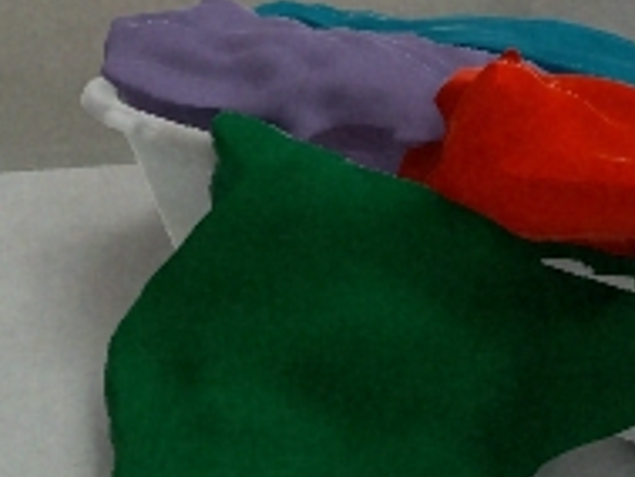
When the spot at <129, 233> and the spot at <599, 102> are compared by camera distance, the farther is the spot at <129, 233>.
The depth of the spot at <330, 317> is 0.223m.
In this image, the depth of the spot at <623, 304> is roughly 0.222m.
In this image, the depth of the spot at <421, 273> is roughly 0.221m.
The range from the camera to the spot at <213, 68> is 0.308m.
